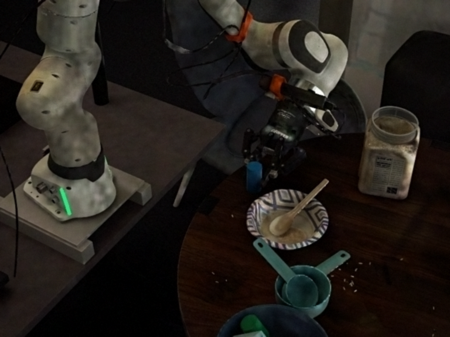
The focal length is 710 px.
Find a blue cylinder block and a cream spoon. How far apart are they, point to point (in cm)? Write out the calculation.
Blue cylinder block: pixel (251, 176), depth ≈ 137.5 cm
Cream spoon: pixel (276, 229), depth ≈ 132.1 cm
Offset across the image ≈ 10.6 cm
Depth offset = 137.5 − 132.1 = 5.4 cm
Distance = √(offset across the image² + depth offset²) = √(10.6² + 5.4²) = 11.9 cm
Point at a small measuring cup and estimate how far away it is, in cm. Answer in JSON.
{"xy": [295, 284], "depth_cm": 120.3}
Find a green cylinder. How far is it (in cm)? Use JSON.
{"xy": [248, 327], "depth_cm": 108.6}
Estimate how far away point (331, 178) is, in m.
1.436
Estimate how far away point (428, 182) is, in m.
1.422
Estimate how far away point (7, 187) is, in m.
1.795
